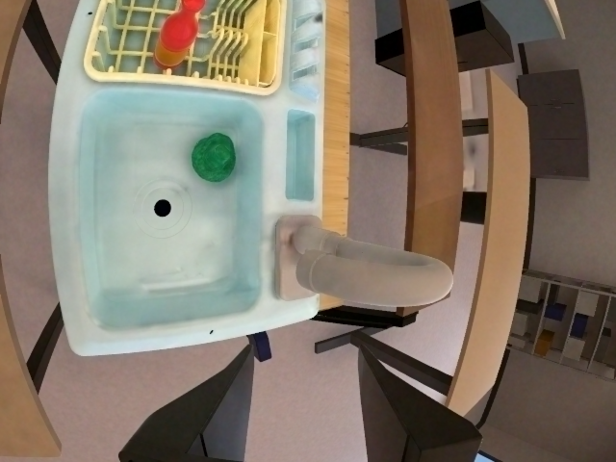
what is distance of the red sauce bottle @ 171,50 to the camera About 0.203 metres
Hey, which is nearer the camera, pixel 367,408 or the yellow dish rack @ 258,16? Pixel 367,408
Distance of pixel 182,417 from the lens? About 0.073 metres
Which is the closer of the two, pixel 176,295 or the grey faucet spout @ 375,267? The grey faucet spout @ 375,267
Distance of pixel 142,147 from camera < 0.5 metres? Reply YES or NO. YES
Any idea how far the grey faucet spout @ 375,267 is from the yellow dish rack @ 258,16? About 0.275 metres
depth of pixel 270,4 About 0.253 metres
